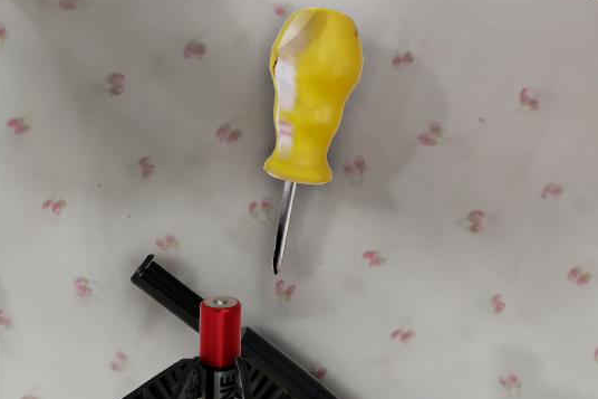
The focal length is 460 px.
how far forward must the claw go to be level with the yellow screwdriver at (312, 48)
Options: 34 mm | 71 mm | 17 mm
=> 71 mm
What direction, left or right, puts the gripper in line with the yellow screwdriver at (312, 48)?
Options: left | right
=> right
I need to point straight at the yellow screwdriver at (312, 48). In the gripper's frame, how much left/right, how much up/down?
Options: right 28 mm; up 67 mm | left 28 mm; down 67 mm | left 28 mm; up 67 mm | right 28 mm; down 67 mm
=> right 28 mm; up 67 mm
